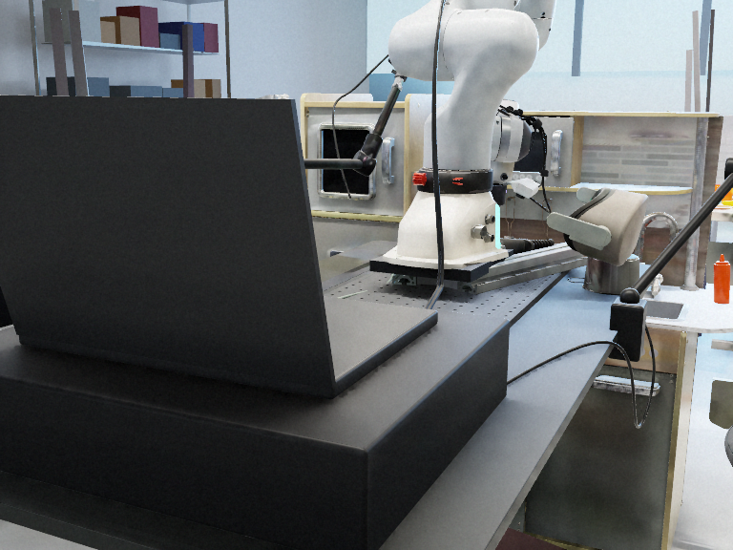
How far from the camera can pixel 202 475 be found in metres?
0.621

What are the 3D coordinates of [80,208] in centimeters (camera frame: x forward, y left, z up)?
(66.5, 22.8, 5.3)

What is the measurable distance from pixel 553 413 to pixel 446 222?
1.574 feet

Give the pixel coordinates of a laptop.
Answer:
[176, 197]

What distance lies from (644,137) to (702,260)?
327 millimetres

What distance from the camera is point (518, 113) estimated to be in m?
1.756

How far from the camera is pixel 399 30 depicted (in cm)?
134.4

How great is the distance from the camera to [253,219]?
1.959ft

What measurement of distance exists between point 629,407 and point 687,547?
0.420m

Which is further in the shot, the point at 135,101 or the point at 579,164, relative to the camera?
the point at 579,164

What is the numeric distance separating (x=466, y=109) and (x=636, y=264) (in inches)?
14.93

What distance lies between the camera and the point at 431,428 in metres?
0.679

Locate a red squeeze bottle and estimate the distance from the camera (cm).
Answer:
(722, 286), 186.0 cm

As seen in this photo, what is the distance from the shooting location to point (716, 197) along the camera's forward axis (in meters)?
1.247

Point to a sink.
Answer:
[678,309]

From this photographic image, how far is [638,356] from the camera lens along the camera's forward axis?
1.151m

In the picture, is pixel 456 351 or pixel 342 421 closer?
pixel 342 421

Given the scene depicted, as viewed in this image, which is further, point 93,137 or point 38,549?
point 38,549

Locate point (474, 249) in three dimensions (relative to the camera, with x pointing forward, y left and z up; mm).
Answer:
(1320, -172, 40)

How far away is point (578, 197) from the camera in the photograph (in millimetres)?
1474
